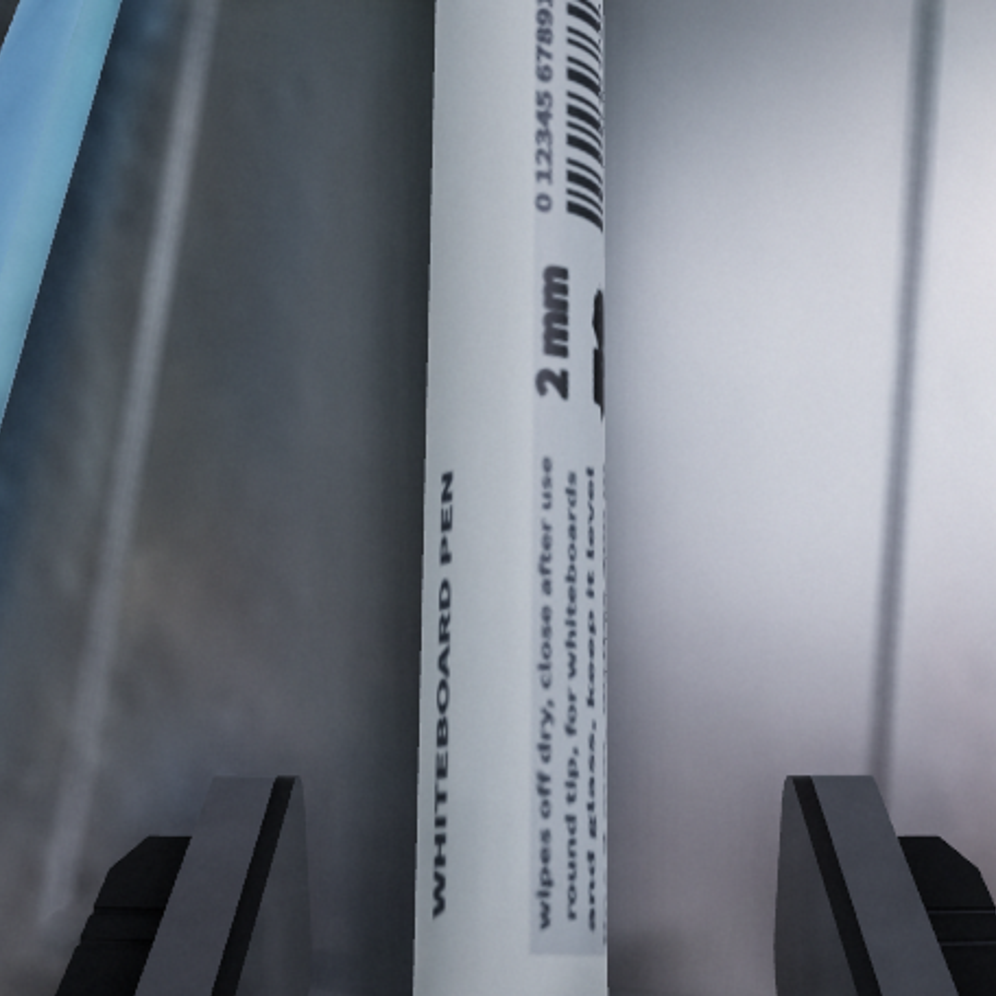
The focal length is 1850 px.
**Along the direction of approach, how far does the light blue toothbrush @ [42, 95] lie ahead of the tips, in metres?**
approximately 0.058 metres

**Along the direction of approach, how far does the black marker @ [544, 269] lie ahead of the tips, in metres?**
approximately 0.039 metres

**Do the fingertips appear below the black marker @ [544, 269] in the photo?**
yes

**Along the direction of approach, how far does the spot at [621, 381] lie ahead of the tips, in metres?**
approximately 0.051 metres

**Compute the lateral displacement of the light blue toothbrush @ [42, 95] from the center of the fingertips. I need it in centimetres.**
left by 5.0 centimetres

